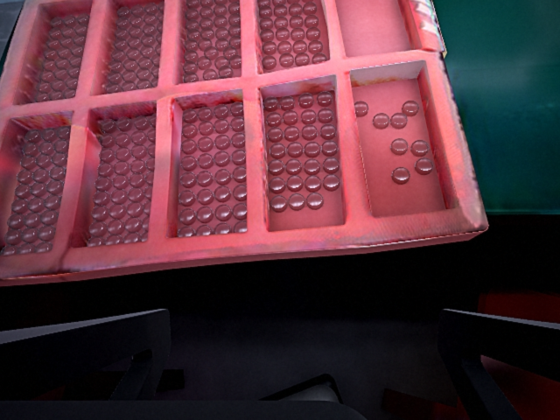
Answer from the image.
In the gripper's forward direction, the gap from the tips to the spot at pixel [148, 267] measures 14.4 cm.
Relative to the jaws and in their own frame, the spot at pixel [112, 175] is 16.7 cm left, 4.0 cm up and 20.1 cm forward.
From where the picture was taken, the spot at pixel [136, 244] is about 25.3 cm away.
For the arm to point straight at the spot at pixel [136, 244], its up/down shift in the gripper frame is 1.0 cm down.
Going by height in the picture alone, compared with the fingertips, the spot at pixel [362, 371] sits lower.
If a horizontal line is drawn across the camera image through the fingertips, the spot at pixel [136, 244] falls above it.
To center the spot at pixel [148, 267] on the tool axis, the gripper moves 11.5 cm left and 2.9 cm down.
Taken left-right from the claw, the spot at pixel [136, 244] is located 12.2 cm left.
